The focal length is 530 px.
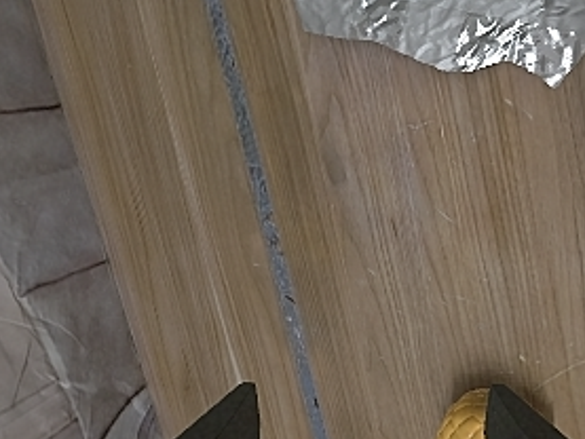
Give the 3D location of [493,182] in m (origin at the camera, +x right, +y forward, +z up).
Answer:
(0.149, 0.374, 0.026)

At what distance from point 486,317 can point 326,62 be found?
243 millimetres

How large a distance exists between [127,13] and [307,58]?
21.9 cm

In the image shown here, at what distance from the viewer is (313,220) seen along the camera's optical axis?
48.7cm

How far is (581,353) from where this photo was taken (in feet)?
1.171

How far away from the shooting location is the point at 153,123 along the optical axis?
1.934 ft

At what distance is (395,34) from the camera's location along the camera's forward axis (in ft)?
1.256

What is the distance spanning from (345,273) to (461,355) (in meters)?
0.126

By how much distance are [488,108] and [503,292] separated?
0.138 metres

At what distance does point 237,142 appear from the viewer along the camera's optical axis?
523 millimetres

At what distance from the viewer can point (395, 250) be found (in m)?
0.439

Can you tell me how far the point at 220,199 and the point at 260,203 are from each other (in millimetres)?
52

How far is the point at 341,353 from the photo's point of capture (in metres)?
0.502

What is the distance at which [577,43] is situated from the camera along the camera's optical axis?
1.040 feet

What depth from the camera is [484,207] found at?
1.254ft

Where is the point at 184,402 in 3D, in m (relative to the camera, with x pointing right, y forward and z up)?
(-0.126, 0.676, -0.228)

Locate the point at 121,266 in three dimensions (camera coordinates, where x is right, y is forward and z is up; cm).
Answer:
(-19.8, 68.6, -6.1)
